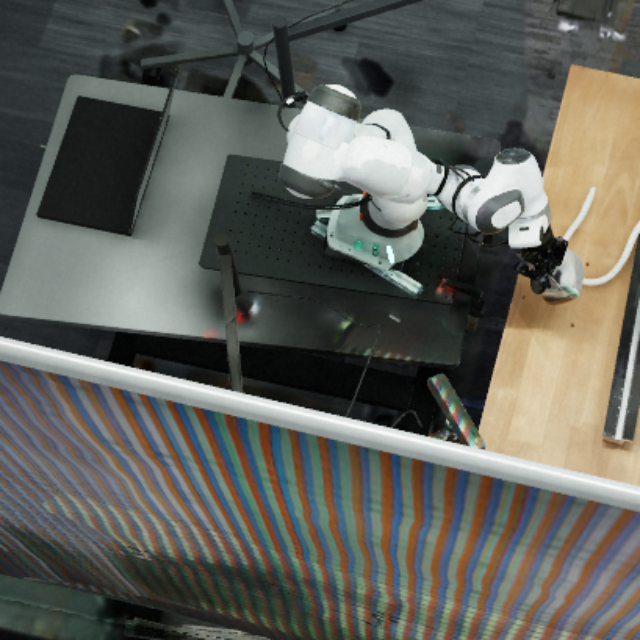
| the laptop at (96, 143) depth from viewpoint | 3.35 meters. |
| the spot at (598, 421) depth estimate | 3.09 meters. |
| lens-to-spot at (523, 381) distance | 3.13 meters. |
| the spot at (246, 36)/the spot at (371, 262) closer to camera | The spot at (371, 262). |
